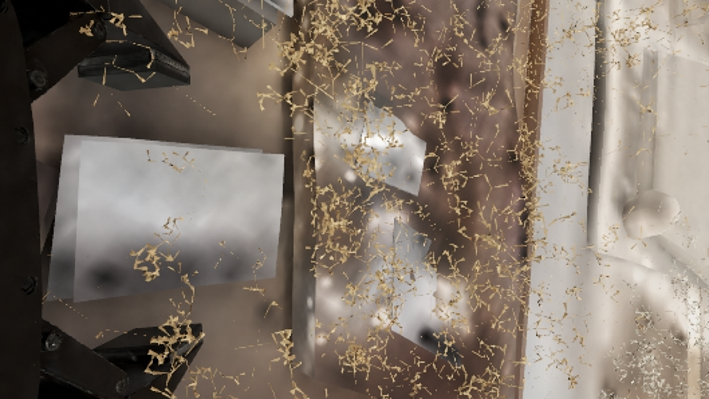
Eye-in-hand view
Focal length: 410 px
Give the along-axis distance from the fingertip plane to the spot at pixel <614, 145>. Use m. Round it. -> 0.29 meters
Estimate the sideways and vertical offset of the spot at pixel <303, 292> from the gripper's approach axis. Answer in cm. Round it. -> 4 centimeters to the right, 4 centimeters down
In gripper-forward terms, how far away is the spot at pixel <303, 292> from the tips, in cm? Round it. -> 4 centimeters
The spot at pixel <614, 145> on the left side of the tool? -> no
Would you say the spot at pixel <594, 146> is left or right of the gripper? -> right
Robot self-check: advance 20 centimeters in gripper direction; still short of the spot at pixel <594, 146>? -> yes
